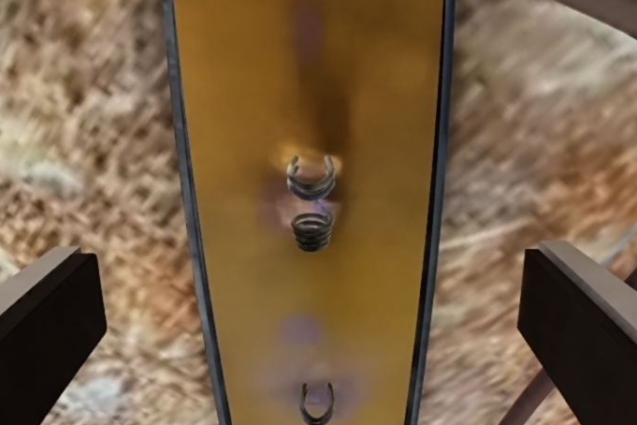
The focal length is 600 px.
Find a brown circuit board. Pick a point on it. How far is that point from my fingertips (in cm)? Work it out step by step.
Where the fingertips would meet: pixel (308, 291), depth ≈ 8.3 cm
Brown circuit board: pixel (278, 179), depth ≈ 9.8 cm
Forward = object depth - fingertip depth = 9.8 - 8.3 = 1.5 cm
Right of the fingertips ≈ -0.5 cm
Down from the fingertips ≈ -1.7 cm
Total distance = sqrt(forward^2 + right^2 + down^2) = sqrt(1.5^2 + (-0.5)^2 + (-1.7)^2) = 2.3 cm
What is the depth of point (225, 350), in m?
0.12
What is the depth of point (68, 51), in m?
0.09
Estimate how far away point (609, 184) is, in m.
0.11
